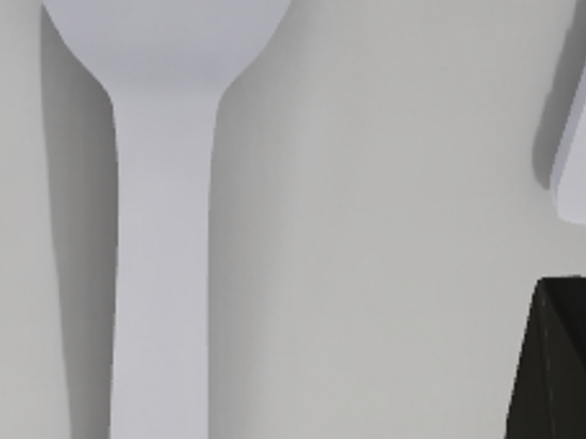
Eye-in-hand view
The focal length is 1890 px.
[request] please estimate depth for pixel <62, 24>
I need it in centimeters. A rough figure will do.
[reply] Along the camera's viewing axis, pixel <62, 24> is 16 centimetres out.
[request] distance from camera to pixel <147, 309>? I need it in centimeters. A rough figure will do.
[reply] Looking through the camera, pixel <147, 309> is about 17 centimetres away.
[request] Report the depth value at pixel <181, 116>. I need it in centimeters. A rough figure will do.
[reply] Pixel <181, 116> lies at roughly 16 centimetres from the camera.
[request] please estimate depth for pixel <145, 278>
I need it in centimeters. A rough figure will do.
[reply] From the look of it, pixel <145, 278> is 17 centimetres from the camera.
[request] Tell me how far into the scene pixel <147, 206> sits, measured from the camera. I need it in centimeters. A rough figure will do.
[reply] The z-distance from the camera to pixel <147, 206> is 16 centimetres.
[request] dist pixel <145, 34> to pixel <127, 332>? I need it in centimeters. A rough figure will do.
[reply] From pixel <145, 34> to pixel <127, 332> it is 3 centimetres.
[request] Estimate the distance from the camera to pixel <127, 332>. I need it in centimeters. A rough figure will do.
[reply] Measured from the camera, pixel <127, 332> is 18 centimetres away.
